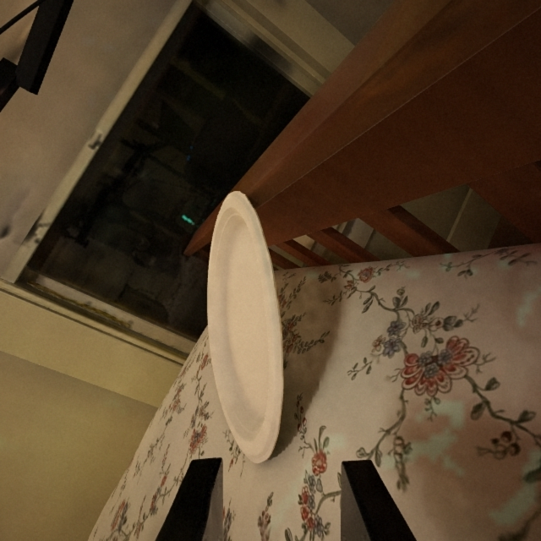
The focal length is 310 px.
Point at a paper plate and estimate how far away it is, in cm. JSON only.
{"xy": [253, 336], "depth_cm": 30.2}
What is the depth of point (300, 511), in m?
0.197
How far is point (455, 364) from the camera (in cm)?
16.2
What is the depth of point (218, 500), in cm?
6.4
